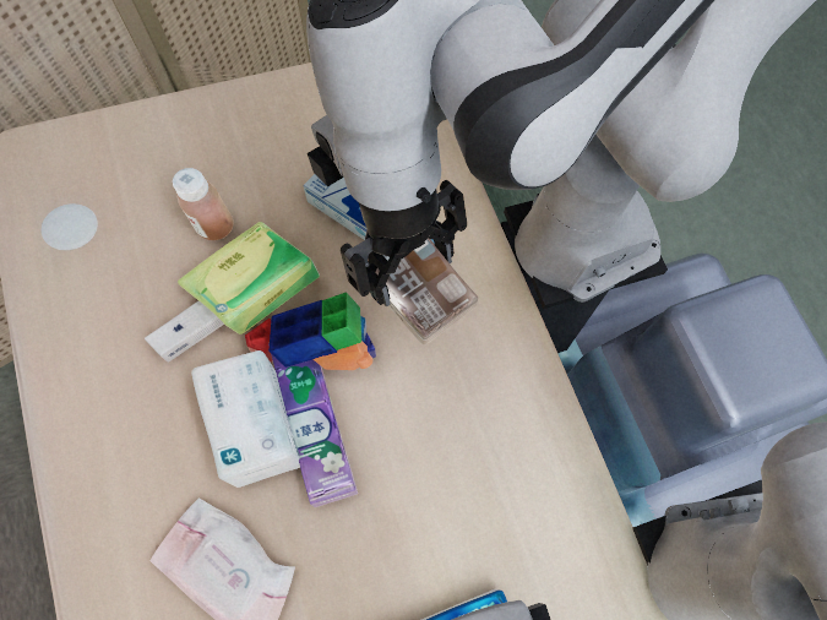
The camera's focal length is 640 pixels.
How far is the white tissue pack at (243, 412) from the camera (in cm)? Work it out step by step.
True size ~ 15.5 cm
Endpoints: (228, 359), (262, 478)
Apparent size = sqrt((262 - 228)**2 + (478 - 359)**2) = 124 px
Distance = focal length * true size / apparent size = 640 * 15.5 / 124 = 80.0 cm
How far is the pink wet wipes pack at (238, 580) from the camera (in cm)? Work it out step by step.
True size ~ 17.1 cm
Endpoints: (174, 526), (279, 615)
Apparent size = sqrt((279 - 174)**2 + (615 - 526)**2) = 138 px
Distance = focal length * true size / apparent size = 640 * 17.1 / 138 = 79.3 cm
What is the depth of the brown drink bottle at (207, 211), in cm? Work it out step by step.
True size ~ 5.2 cm
Endpoints: (190, 221), (224, 202)
Apparent size = sqrt((224 - 190)**2 + (221 - 202)**2) = 39 px
Distance = focal length * true size / apparent size = 640 * 5.2 / 39 = 85.3 cm
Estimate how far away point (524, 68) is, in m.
0.42
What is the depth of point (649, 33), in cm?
41.9
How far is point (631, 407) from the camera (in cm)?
108.3
